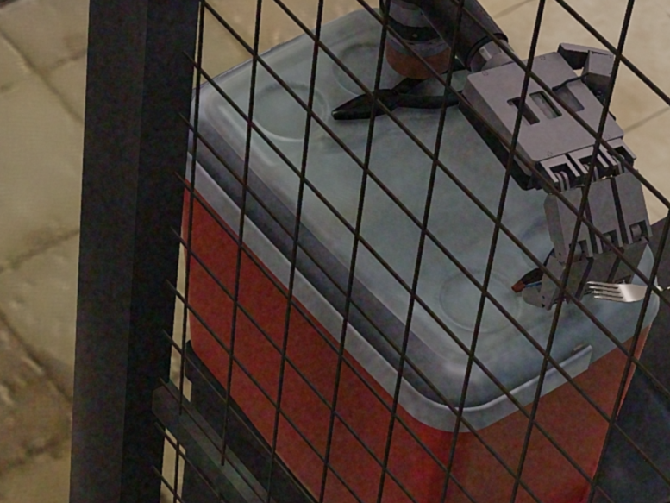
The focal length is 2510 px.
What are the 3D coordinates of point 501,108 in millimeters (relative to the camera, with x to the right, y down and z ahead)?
(145, -125, 2192)

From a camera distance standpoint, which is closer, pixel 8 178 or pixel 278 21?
pixel 8 178

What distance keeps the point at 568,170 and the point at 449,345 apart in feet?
0.638

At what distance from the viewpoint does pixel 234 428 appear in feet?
8.797

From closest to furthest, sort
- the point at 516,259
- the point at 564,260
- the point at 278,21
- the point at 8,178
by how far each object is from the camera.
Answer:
the point at 564,260 < the point at 516,259 < the point at 8,178 < the point at 278,21

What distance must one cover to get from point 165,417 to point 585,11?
220.7cm

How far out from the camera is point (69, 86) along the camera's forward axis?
377.0cm

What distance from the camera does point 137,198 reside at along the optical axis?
168.1 centimetres

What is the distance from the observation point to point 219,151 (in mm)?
2363

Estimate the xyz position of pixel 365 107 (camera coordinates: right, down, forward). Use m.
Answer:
(0.029, -0.137, 2.394)

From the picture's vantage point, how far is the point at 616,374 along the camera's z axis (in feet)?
7.816

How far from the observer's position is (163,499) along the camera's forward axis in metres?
3.302

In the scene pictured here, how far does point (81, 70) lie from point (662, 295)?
8.550 feet

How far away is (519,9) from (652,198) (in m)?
0.423

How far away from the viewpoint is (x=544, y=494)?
2489 mm

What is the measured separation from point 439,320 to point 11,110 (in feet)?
7.665

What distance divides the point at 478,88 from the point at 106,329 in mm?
514

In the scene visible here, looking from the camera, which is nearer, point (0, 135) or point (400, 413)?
point (400, 413)

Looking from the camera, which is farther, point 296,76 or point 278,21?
point 278,21

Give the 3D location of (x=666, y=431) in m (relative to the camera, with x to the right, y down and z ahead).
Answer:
(0.353, 0.192, 2.674)

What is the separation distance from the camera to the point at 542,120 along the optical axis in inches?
86.28

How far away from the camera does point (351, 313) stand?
2277 mm

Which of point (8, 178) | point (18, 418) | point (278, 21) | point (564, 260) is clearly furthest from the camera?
point (278, 21)
